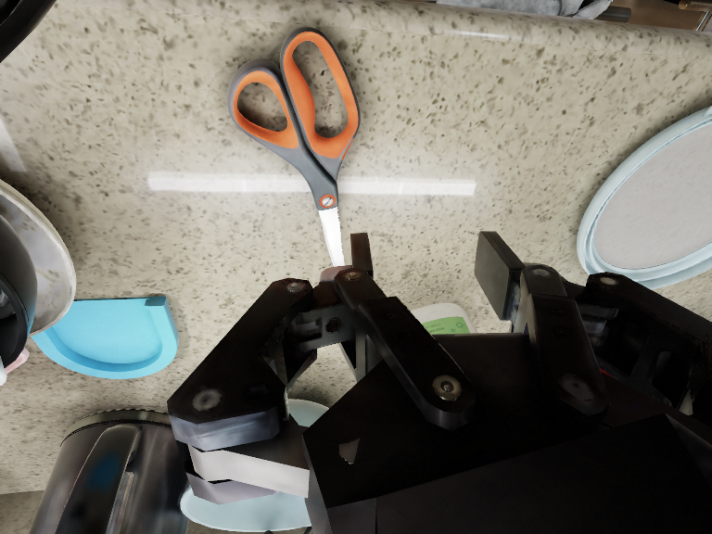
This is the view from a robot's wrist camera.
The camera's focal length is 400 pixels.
| camera distance difference the surface at <286, 511> vs the surface at <502, 404> | 44cm |
| distance camera to the surface at <132, 81> | 23cm |
| the surface at <306, 236> camera distance | 32cm |
| estimated depth of the surface at <355, 238> | 16cm |
| dist the surface at <132, 81> to the surface at <286, 511> | 52cm |
